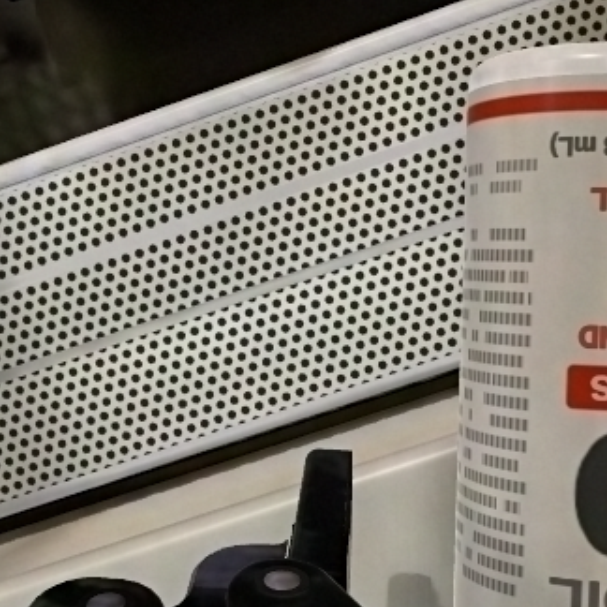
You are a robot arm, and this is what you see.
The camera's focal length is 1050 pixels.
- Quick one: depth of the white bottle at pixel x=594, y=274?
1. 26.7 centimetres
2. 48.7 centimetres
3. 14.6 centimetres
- 3. 14.6 centimetres
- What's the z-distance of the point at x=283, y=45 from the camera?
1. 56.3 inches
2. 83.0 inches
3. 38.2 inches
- 3. 38.2 inches
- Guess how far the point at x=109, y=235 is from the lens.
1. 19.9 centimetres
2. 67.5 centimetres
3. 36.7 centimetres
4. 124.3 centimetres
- 3. 36.7 centimetres
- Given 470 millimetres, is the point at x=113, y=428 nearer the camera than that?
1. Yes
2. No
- 1. Yes
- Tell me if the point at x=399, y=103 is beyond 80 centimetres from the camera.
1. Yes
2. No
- 2. No
